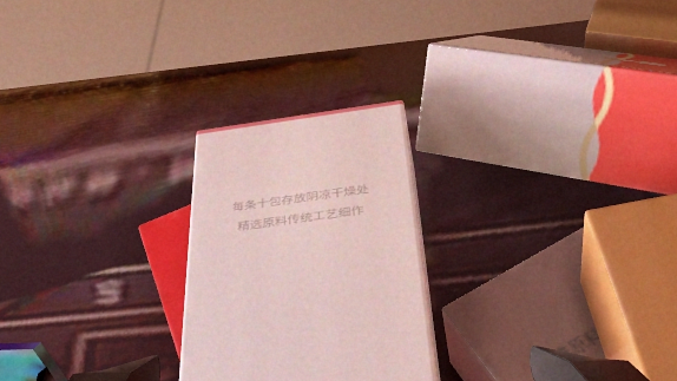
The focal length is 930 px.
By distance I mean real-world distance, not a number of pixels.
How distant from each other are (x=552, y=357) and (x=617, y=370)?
0.022 meters

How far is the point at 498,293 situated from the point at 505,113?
0.077 metres

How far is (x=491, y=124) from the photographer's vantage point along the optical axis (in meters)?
0.402

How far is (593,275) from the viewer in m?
0.345

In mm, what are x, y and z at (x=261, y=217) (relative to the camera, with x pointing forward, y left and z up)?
(365, 30, -11)

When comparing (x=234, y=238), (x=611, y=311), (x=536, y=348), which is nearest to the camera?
(x=536, y=348)

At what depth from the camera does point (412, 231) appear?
0.349 meters

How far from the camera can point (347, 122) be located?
1.276 ft

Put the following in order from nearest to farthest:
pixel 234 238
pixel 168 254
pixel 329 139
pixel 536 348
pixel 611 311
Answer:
pixel 536 348, pixel 611 311, pixel 234 238, pixel 329 139, pixel 168 254

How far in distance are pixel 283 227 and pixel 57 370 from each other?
0.109 metres

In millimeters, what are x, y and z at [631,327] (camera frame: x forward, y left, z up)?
(308, -95, -44)

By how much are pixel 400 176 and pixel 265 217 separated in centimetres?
5.5

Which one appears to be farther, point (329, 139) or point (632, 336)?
point (329, 139)

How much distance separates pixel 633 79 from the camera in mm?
377

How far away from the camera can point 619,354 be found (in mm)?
327

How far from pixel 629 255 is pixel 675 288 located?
0.019 metres

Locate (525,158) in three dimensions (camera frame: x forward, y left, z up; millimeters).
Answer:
(400, -79, 13)

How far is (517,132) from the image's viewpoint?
399mm

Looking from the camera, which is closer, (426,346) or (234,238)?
(426,346)

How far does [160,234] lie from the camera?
427 millimetres

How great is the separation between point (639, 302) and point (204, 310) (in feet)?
0.498

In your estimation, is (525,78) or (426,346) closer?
(426,346)

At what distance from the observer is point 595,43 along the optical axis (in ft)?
1.521
